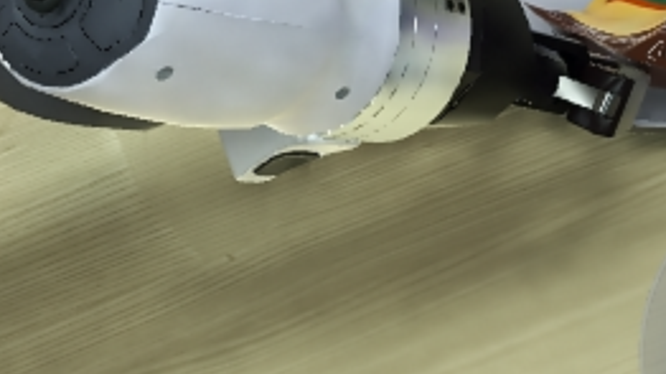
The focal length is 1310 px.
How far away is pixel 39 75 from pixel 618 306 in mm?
325

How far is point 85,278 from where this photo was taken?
71.2cm

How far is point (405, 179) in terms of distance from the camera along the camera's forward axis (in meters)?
0.702

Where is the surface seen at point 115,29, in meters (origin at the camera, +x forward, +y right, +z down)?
(0.404, -0.067, -0.049)

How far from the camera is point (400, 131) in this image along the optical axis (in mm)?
528

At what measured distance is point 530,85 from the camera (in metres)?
0.572

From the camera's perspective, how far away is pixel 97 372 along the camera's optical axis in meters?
0.674

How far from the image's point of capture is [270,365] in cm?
65.4

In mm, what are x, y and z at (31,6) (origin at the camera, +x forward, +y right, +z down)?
(414, -96, -58)

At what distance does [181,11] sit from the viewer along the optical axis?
1.336 ft

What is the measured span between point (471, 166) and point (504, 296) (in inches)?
3.25

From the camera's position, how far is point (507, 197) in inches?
26.81

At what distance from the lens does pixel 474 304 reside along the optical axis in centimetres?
64.8

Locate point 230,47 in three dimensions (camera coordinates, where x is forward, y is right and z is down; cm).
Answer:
(42.4, -3.3, -4.5)

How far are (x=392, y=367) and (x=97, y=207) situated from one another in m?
0.207
